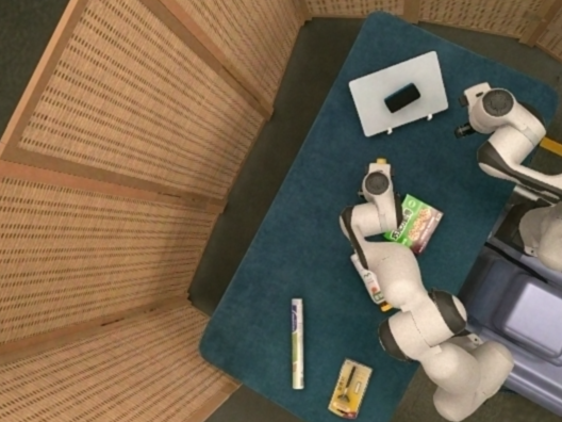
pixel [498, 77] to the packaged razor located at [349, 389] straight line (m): 1.18
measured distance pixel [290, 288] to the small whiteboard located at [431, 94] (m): 0.82
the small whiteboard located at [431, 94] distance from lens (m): 1.97
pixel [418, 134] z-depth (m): 2.06
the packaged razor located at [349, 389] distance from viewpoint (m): 2.04
